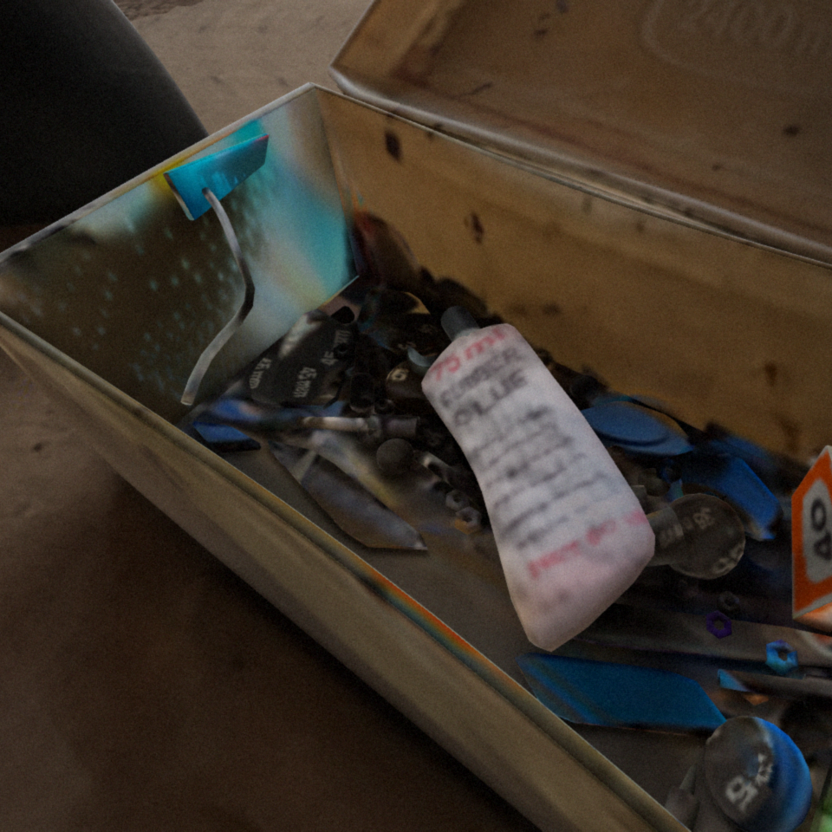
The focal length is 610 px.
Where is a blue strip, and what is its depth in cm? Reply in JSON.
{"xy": [635, 693], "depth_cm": 20.7}
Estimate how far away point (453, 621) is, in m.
0.22
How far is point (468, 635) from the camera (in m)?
0.22
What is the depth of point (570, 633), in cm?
18.8
